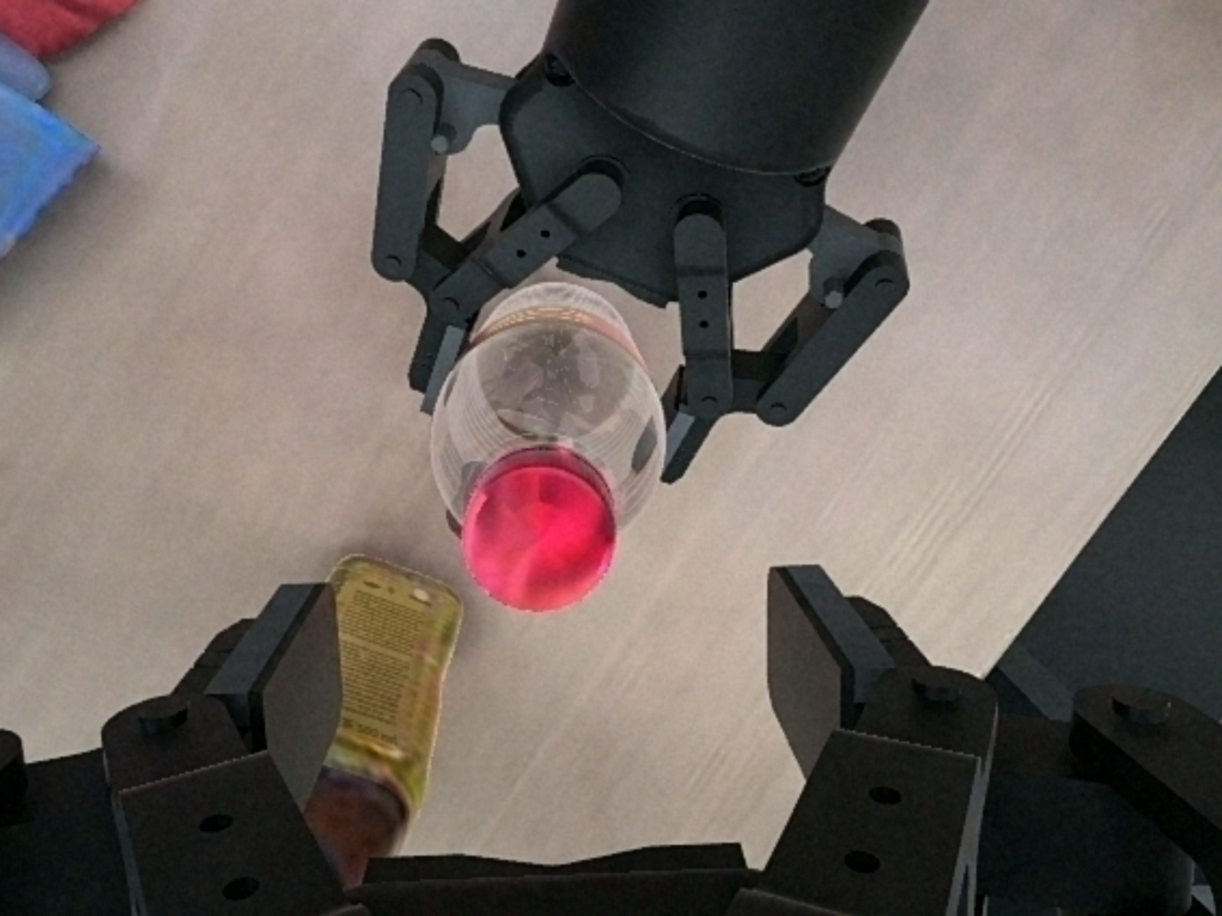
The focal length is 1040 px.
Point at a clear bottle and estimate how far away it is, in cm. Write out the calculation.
Pixel: (589, 358)
Endpoints: (433, 409), (663, 412)
Apparent span = sqrt((663 - 433)**2 + (412 - 409)**2) = 230 px
Real span ~ 5.8 cm
Distance from the camera = focal length * real span / apparent span = 1040 * 5.8 / 230 = 26.2 cm
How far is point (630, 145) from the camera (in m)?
0.25
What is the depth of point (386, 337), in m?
0.43
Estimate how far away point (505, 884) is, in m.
0.08
